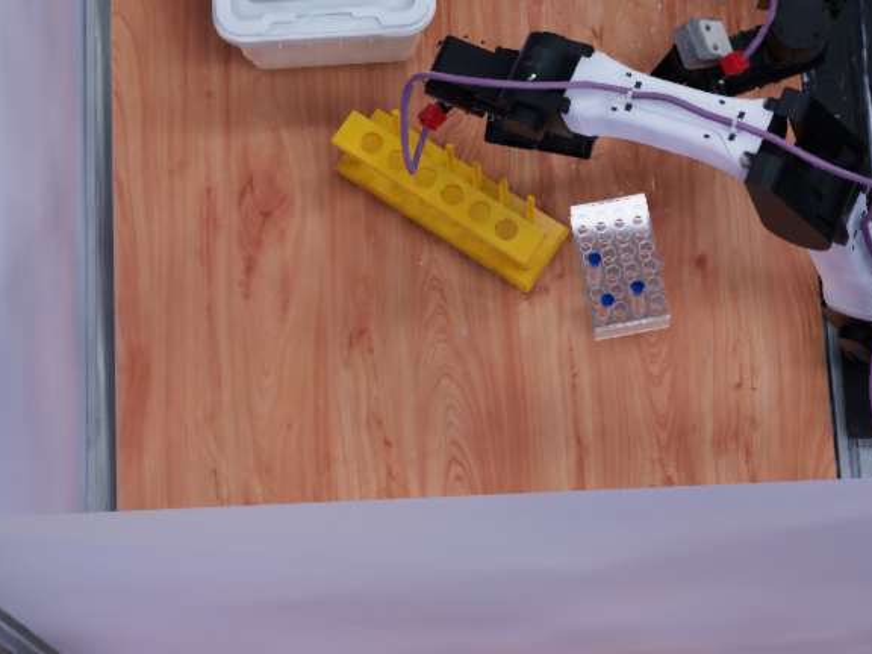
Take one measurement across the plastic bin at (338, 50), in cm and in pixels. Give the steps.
Physical size: about 17.4 cm
Edge pixels: (242, 52), (414, 48)
Apparent size = sqrt((414 - 242)^2 + (52 - 48)^2) = 172 px
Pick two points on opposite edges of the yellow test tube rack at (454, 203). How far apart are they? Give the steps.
Physical size: about 24.9 cm
Edge pixels: (342, 124), (550, 257)
Apparent size = sqrt((550 - 342)^2 + (257 - 124)^2) = 247 px
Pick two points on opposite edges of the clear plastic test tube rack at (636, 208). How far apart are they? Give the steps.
Physical size: about 13.6 cm
Edge pixels: (606, 199), (633, 333)
Apparent size = sqrt((633 - 606)^2 + (333 - 199)^2) = 137 px
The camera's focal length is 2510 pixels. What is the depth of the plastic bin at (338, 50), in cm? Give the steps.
Depth = focal length * physical size / apparent size = 2510 * 17.4 / 172 = 253.9 cm
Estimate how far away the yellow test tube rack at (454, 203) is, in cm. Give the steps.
Depth = focal length * physical size / apparent size = 2510 * 24.9 / 247 = 253.0 cm
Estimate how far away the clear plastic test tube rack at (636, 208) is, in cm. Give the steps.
Depth = focal length * physical size / apparent size = 2510 * 13.6 / 137 = 249.2 cm
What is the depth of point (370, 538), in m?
1.681
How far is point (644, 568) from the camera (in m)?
1.836
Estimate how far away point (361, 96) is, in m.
2.583
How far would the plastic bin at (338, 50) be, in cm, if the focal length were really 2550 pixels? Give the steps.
Depth = focal length * physical size / apparent size = 2550 * 17.4 / 172 = 258.0 cm
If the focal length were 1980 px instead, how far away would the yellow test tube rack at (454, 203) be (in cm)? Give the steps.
Depth = focal length * physical size / apparent size = 1980 * 24.9 / 247 = 199.6 cm
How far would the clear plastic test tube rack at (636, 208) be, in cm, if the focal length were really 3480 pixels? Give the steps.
Depth = focal length * physical size / apparent size = 3480 * 13.6 / 137 = 345.5 cm
